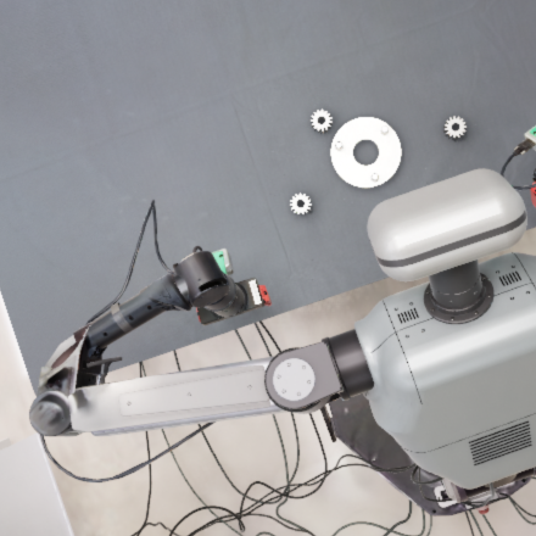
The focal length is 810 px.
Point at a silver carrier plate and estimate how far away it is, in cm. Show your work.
Position in the image: (380, 134)
Opposite edges: (366, 117), (366, 187)
Size in the image = 187 − 117 = 70 px
Real size ≈ 13.7 cm
Distance = focal length × real size ÷ size in the image = 810 × 13.7 ÷ 70 = 158.5 cm
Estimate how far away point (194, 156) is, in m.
1.594
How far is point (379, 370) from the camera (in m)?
1.090
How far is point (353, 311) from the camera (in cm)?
249.0
